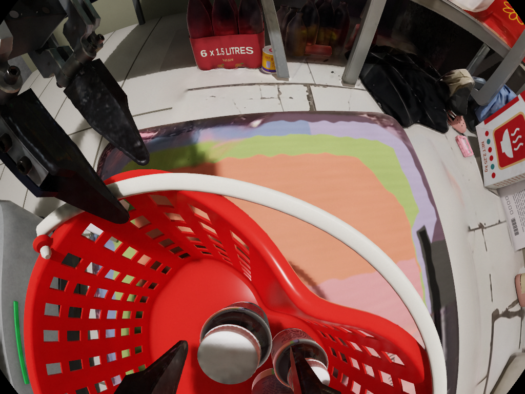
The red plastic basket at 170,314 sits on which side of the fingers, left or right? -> left
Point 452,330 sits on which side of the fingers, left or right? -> right
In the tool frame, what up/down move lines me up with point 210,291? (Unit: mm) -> down by 24 mm
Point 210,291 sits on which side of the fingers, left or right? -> left
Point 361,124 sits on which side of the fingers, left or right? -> right
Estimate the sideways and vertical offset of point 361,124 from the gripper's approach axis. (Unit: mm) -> right by 145 mm; up by 149 mm
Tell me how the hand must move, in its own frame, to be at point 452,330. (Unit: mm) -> right by 236 mm; down by 95 mm; forward by 58 mm
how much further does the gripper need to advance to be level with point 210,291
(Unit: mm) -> 92 mm
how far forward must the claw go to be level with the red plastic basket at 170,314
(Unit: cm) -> 7.9 cm
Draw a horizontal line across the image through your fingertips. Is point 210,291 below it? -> no
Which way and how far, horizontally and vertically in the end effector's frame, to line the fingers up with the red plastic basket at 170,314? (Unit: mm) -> left by 72 mm; down by 46 mm
